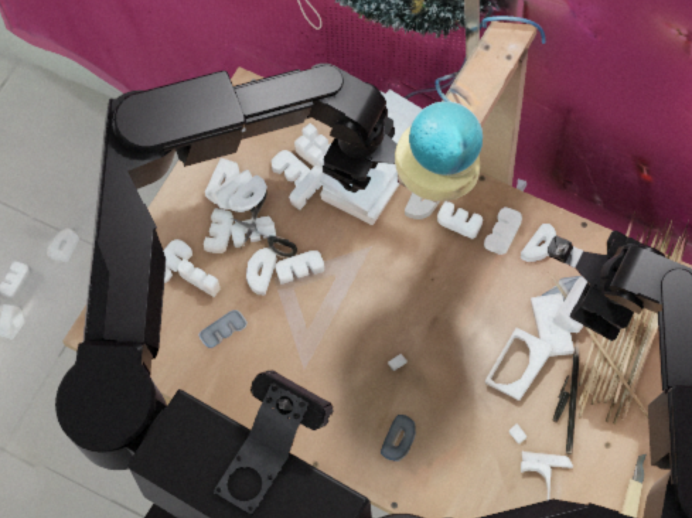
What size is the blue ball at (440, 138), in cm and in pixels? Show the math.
Real size ~ 8.8 cm
Opposite edges: (408, 138), (482, 138)
Apparent size = 482 - 408 = 74 px
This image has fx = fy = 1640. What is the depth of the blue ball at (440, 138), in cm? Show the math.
Distance = focal length * real size / apparent size = 1640 * 8.8 / 74 = 195.0 cm
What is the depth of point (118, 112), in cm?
207.8
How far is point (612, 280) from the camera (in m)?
2.079
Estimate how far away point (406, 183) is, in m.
2.035
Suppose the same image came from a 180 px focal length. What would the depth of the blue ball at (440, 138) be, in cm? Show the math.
Distance = focal length * real size / apparent size = 180 * 8.8 / 74 = 21.4 cm
